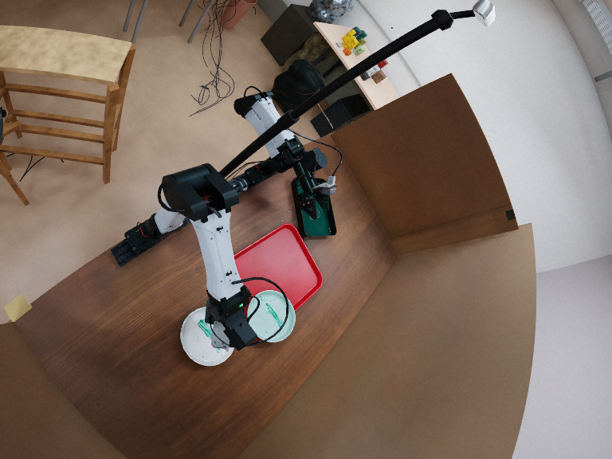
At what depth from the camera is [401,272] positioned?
1.361m

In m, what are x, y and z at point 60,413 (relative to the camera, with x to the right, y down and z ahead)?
(-0.596, 0.447, 0.371)

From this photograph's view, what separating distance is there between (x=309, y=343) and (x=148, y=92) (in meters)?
1.896

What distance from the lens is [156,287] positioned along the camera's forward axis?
2.409ft

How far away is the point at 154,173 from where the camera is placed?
1516 mm

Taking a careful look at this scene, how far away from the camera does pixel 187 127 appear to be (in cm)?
173.0

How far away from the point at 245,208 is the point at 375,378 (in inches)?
29.85

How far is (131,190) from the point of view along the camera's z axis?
1.401 m

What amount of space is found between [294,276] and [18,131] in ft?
4.602

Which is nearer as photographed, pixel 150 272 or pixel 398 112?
pixel 150 272

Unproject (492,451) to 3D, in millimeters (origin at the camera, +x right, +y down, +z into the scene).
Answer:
(407, 485, 364)

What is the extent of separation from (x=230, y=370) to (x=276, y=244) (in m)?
0.492

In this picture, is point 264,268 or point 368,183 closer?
point 264,268

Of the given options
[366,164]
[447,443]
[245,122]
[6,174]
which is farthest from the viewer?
[245,122]

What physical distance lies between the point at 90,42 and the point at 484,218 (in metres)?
1.821

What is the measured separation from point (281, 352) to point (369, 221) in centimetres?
83.7

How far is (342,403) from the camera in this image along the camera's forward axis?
771 millimetres

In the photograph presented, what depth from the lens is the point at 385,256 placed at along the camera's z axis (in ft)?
4.868

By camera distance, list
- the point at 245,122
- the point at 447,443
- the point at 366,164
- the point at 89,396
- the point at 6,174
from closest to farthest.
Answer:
1. the point at 447,443
2. the point at 89,396
3. the point at 6,174
4. the point at 366,164
5. the point at 245,122

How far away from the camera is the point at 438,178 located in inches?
46.99

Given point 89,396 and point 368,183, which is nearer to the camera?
point 89,396

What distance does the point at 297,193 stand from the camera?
1128 mm

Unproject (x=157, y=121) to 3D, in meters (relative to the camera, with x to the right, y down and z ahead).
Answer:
(-1.007, -0.732, 1.587)
